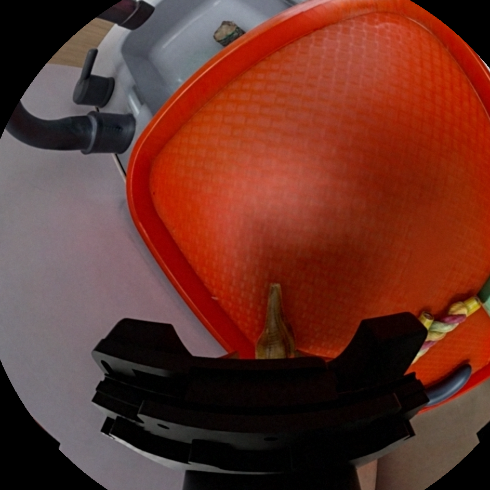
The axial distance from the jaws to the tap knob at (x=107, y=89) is 67 mm.
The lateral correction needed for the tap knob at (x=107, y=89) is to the left.
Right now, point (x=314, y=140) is 156 mm from the gripper tips.
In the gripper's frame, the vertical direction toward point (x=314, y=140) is up.
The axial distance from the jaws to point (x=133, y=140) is 61 mm.
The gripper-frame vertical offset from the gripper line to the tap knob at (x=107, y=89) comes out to 256 mm up.
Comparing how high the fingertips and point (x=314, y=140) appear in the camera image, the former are lower.
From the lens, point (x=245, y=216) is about 128 mm away.
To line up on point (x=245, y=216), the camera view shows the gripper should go up.
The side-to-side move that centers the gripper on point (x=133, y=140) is 125 mm left.
